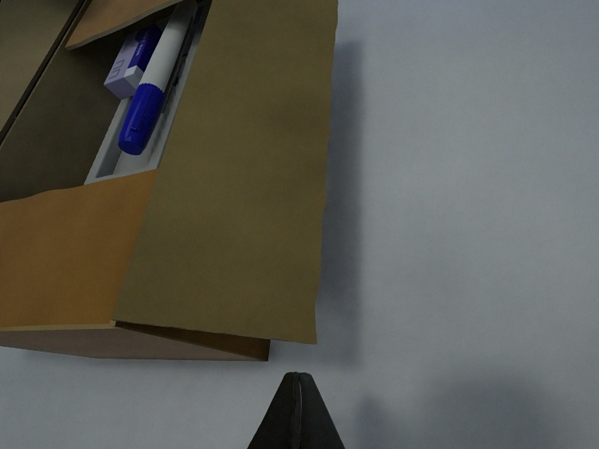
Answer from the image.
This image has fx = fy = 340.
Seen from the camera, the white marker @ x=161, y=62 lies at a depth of 203 millimetres.
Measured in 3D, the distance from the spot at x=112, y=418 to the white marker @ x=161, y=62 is 224 millimetres.
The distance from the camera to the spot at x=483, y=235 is 183 millimetres.
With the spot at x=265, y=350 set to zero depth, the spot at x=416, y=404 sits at -34 millimetres.
